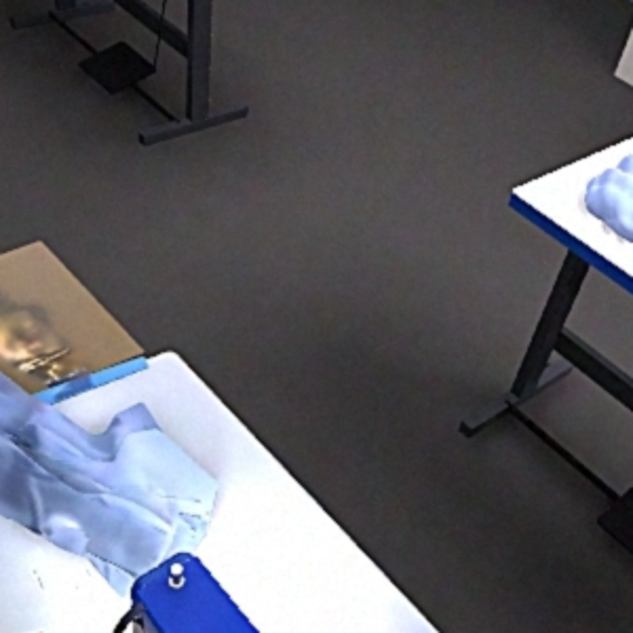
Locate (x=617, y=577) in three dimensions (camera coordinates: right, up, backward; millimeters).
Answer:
(736, -639, -2056)

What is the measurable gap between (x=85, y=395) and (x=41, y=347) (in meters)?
0.12

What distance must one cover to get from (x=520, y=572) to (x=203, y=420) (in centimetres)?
108.8

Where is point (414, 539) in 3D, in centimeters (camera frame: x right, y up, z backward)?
(23.9, -54.4, -207.2)

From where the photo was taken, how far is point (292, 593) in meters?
1.10

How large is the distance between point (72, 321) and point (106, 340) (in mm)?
69

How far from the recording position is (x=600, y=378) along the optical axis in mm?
2236

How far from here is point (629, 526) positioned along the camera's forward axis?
6.947ft

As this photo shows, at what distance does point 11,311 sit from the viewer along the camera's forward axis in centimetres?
142.0

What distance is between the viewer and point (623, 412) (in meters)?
2.48

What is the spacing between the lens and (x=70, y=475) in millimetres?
1165

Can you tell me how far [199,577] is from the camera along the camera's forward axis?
84.7 centimetres

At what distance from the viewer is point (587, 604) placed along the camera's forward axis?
6.525 feet

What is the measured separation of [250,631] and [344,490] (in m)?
1.36

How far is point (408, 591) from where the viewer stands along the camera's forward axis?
1961mm

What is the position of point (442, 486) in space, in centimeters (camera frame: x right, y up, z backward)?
(32.4, -44.0, -220.3)
